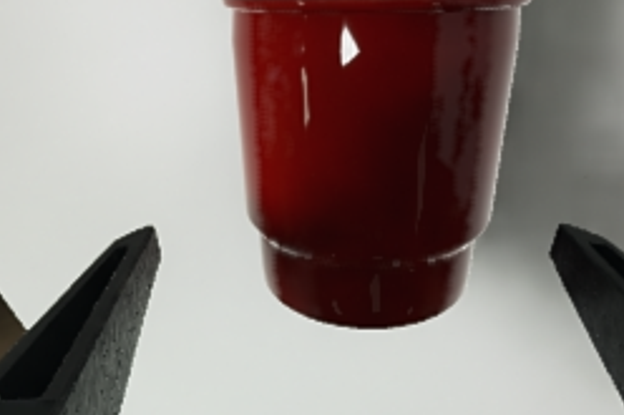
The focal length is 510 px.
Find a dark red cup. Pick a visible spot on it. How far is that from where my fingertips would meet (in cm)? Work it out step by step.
Where the fingertips would meet: pixel (357, 238), depth ~ 12.3 cm
Dark red cup: pixel (373, 202), depth ~ 12.2 cm
Forward = object depth - fingertip depth = 12.2 - 12.3 = -0.1 cm
Right of the fingertips ~ 0.4 cm
Down from the fingertips ~ -0.9 cm
Distance = sqrt(forward**2 + right**2 + down**2) = sqrt((-0.1)**2 + 0.4**2 + (-0.9)**2) = 1.0 cm
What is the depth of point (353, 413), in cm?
24.7
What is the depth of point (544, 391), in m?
0.239
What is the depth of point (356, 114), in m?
0.113
